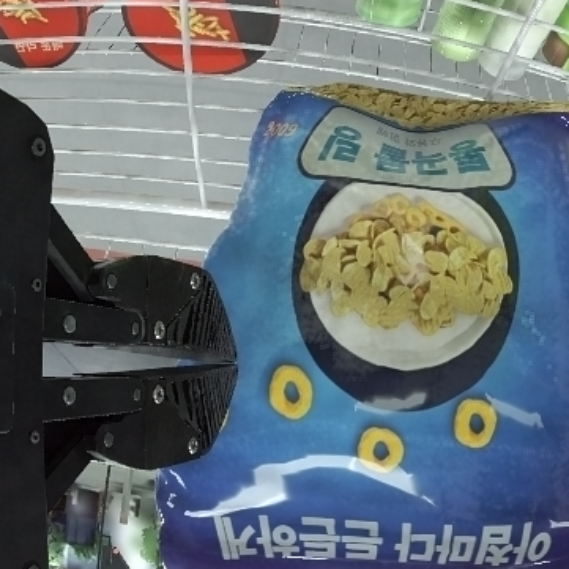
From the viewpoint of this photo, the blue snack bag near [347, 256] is 23.0 cm away.
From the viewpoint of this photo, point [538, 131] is 24.2 cm away.
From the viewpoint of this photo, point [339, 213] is 23.3 cm away.
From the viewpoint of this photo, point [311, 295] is 23.4 cm away.
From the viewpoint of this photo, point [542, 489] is 20.5 cm away.
